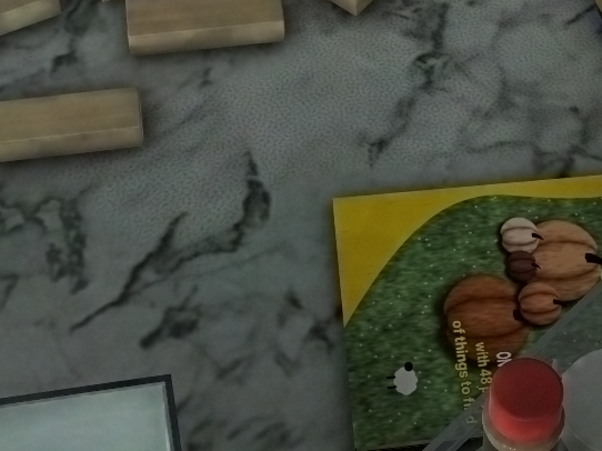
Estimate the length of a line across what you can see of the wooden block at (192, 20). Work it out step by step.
Real size ≈ 7.6 cm
Endpoints: (126, 27), (283, 11)
Size in pixels = √((283 − 126)² + (27 − 11)²) = 158 px
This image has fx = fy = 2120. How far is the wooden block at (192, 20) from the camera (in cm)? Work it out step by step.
Distance from the camera = focal length × real size / size in pixels = 2120 × 7.6 / 158 = 102.0 cm
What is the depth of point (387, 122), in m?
1.002
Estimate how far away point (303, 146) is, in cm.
99.6
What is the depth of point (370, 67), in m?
1.024
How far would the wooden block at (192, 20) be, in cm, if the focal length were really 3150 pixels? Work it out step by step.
Distance from the camera = focal length × real size / size in pixels = 3150 × 7.6 / 158 = 151.5 cm
